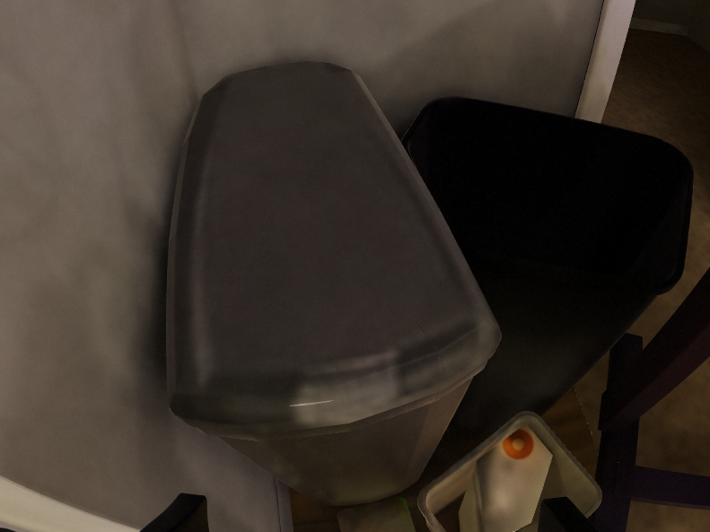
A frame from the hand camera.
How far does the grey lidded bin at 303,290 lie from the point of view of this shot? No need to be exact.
around 31cm
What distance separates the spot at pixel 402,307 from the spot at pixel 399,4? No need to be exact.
around 43cm
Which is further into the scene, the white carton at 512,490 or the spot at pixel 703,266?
the spot at pixel 703,266
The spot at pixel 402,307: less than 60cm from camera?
yep
